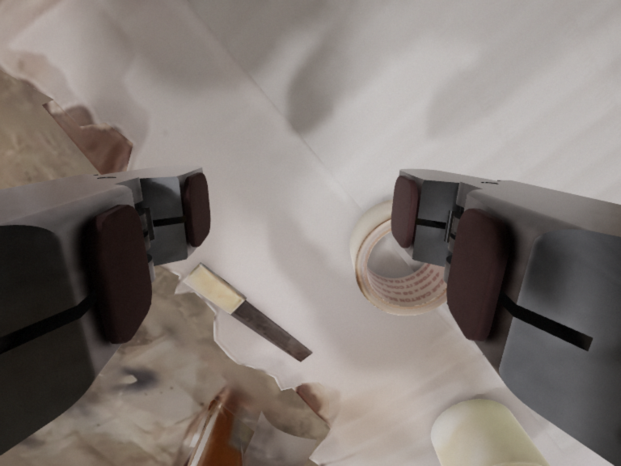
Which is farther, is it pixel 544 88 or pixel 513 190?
pixel 544 88

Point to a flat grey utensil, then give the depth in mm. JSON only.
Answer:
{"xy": [273, 332], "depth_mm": 316}

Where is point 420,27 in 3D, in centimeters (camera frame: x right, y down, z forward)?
(8.7, -16.3, 22.9)

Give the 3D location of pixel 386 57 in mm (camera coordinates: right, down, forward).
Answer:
(62, -143, 236)

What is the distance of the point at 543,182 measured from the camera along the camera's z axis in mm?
267

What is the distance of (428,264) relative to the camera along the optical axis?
0.925 ft

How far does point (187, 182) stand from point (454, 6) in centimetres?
25.0

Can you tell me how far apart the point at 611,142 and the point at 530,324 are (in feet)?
1.046

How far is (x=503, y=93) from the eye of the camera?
24.4 cm

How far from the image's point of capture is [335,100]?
0.806ft

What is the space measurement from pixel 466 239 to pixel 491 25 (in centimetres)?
25.1

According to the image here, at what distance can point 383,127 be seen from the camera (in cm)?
25.2

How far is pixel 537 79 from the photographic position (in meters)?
0.241

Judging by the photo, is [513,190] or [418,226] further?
[418,226]

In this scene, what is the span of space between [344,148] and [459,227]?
0.642 feet

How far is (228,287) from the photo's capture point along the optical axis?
0.297 metres

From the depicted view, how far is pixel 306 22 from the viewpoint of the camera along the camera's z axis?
0.228 meters

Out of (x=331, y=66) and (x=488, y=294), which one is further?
(x=331, y=66)
